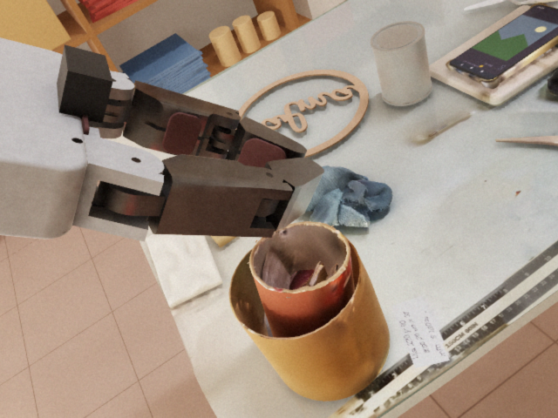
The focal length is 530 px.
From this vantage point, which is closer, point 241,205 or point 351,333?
point 241,205

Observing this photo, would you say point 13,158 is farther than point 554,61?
No

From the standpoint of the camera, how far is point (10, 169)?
0.221 m

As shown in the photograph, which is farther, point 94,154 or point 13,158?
point 94,154

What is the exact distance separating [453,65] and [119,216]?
54.1cm

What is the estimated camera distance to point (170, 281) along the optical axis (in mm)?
590

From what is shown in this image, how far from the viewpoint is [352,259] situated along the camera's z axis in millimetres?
453

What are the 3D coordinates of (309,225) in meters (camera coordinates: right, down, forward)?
(0.025, 0.013, 0.434)

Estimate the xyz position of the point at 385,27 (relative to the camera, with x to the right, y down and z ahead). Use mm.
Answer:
(135, -230, 674)

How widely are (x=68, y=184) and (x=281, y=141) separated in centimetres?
17.1

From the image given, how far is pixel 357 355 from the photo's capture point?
16.42 inches

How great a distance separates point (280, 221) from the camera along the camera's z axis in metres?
0.325

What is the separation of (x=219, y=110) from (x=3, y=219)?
17.9cm

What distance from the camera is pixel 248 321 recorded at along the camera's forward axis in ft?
1.479

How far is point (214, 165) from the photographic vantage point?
0.962ft

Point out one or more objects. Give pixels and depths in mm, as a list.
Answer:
- phone [541,26]: 671 mm
- folded white sheet [180,279]: 585 mm
- yellow-tan cardboard tube [359,327]: 403 mm

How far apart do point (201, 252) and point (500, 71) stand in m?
0.417

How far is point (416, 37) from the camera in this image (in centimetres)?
63.8
